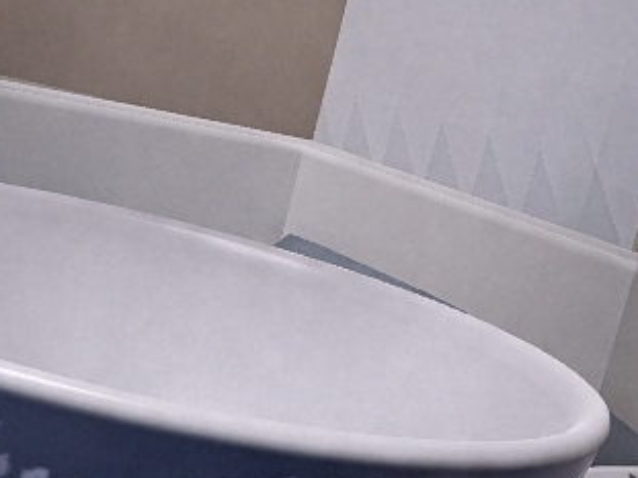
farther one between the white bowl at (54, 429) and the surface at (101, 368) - The surface at (101, 368)
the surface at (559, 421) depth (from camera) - 7.9 in
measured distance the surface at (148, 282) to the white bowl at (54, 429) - 4.5 in
